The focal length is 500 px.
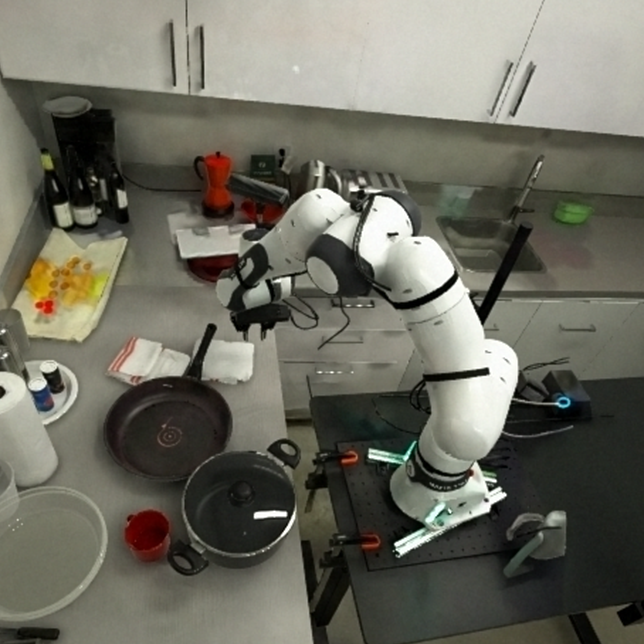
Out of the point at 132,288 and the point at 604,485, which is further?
the point at 132,288

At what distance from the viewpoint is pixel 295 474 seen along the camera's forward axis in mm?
2253

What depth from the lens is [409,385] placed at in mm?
2326

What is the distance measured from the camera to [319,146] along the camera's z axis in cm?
210.7

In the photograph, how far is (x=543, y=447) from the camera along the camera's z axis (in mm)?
1294

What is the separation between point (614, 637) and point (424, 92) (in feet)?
7.248

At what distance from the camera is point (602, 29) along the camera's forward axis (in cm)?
168.0

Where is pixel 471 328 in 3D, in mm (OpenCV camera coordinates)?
(229, 12, 772)

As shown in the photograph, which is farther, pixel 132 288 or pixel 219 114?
pixel 219 114

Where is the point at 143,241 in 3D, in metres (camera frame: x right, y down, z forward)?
(-0.652, -0.287, 1.841)

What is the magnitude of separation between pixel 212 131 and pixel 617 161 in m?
1.825

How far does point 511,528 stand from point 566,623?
136.0 cm

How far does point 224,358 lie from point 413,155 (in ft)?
4.225

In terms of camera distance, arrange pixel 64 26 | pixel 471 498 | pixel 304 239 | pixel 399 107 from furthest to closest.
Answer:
pixel 399 107
pixel 64 26
pixel 471 498
pixel 304 239

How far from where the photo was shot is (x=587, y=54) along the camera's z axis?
1728 millimetres

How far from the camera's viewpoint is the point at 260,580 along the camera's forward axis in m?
1.042

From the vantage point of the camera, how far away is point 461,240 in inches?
94.89
